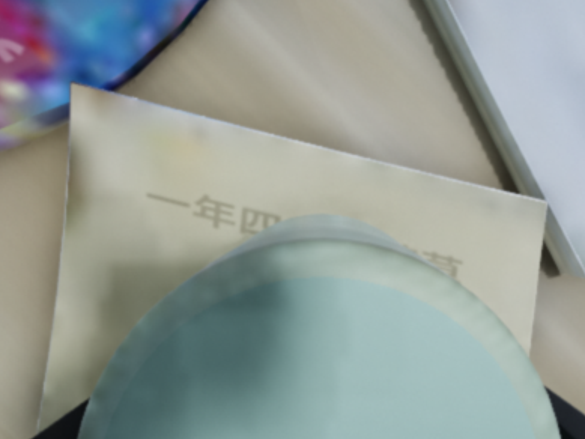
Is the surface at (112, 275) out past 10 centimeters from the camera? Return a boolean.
True
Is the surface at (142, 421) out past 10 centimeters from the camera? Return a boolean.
False
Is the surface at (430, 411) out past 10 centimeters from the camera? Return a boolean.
False
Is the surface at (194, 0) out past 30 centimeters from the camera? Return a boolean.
False
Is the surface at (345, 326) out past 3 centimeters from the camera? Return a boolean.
True
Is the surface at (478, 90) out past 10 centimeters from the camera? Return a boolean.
True
